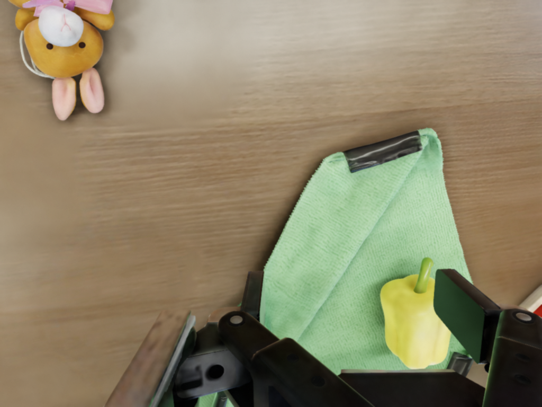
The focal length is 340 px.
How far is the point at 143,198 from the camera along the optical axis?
0.216 meters

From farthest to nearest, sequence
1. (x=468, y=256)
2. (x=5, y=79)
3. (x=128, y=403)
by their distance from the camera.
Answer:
(x=468, y=256), (x=5, y=79), (x=128, y=403)

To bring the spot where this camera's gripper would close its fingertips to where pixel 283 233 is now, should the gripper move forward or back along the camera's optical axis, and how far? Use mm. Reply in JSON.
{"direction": "forward", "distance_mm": 60}

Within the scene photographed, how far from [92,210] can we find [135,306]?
71mm

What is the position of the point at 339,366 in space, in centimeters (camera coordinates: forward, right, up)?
(26.7, 5.4, -13.0)

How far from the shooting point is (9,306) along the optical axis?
0.710 ft

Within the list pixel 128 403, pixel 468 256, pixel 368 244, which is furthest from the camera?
pixel 468 256

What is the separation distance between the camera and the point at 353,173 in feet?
0.753

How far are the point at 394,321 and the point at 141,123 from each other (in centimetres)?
21.1

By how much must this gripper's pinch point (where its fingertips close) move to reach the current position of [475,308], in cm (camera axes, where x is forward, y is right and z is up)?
(-4.4, 3.7, -0.1)

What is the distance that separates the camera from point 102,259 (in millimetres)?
220

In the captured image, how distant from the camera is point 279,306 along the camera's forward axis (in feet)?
0.778

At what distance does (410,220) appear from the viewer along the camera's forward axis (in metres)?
0.249

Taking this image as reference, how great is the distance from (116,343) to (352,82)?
0.239 m

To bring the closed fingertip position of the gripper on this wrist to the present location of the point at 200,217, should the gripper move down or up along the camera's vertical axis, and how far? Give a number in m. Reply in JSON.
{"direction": "up", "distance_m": 0.027}

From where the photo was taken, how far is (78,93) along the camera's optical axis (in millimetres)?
196

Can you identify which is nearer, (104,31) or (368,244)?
(104,31)

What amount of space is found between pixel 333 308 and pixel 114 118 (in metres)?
0.199

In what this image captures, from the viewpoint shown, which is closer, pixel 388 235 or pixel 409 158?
pixel 409 158

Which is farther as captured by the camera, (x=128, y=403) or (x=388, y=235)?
(x=388, y=235)

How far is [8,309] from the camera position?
0.711 ft

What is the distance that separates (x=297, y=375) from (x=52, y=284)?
0.203 metres

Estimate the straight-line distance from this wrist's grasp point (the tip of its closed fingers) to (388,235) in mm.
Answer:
98

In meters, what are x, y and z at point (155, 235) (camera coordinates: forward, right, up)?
(0.222, -0.076, -0.021)

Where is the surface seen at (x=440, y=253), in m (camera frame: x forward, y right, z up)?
(0.260, 0.130, -0.039)

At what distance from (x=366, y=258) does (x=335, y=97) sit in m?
0.118

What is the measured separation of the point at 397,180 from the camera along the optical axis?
22.6cm
